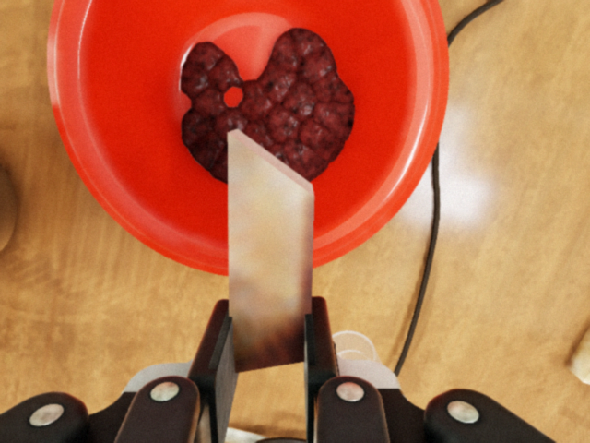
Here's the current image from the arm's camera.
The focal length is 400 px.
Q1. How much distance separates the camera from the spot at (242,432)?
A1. 9.2 in.

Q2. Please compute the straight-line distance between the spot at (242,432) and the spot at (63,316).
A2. 4.8 in.

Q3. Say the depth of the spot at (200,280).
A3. 8.6 in.

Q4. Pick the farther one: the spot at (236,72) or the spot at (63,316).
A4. The spot at (63,316).

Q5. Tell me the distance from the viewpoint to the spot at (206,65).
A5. 7.1 in.

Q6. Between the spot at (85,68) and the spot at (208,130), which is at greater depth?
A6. The spot at (208,130).

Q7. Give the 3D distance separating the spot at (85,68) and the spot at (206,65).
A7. 2.1 in.

